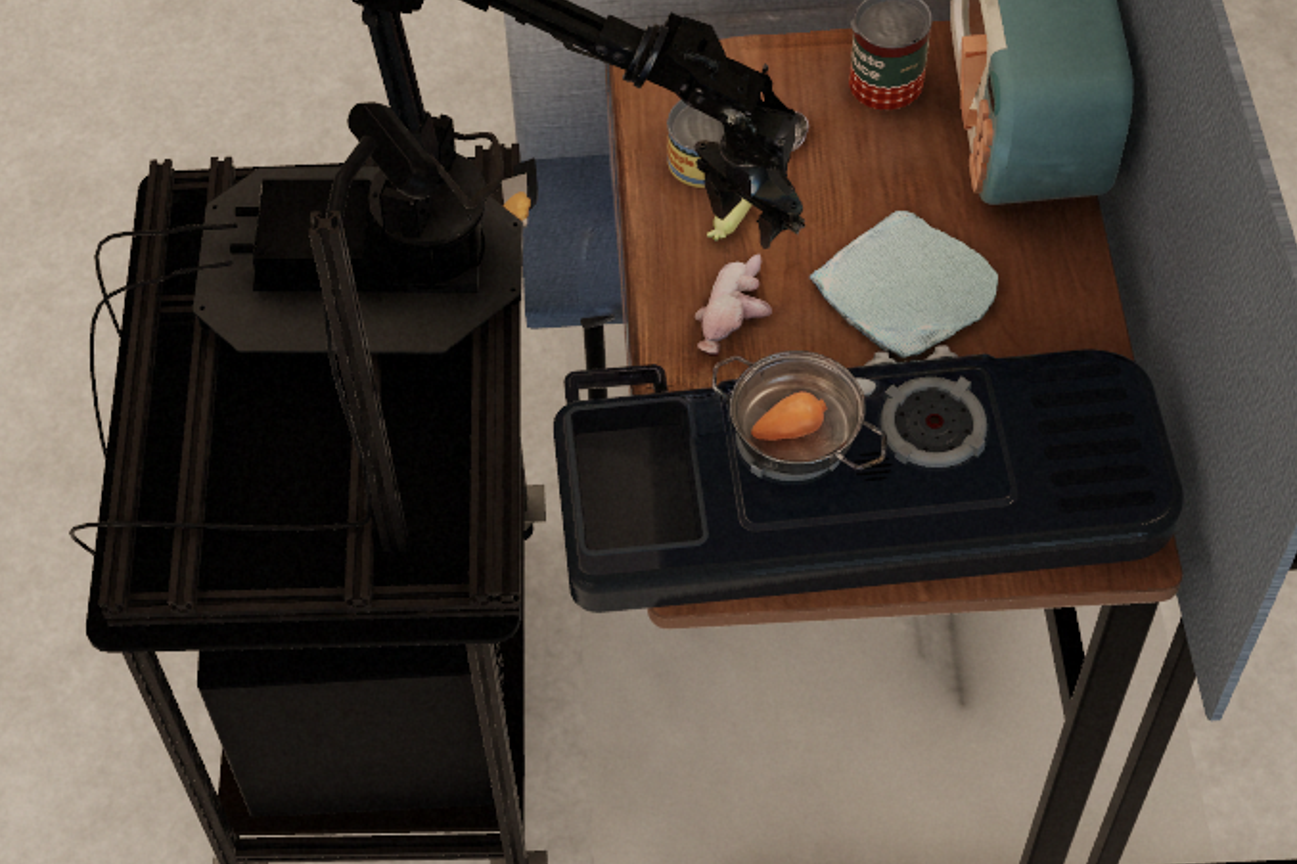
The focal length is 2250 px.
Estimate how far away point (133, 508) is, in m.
1.865
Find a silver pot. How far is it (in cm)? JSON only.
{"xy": [788, 378], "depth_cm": 175.4}
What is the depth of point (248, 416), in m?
1.951
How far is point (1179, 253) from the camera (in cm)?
173.0
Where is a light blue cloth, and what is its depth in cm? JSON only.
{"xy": [933, 292], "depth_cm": 185.3}
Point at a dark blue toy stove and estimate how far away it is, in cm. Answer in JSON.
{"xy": [1060, 483], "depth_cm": 170.0}
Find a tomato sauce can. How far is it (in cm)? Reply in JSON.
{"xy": [884, 22], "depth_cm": 193.0}
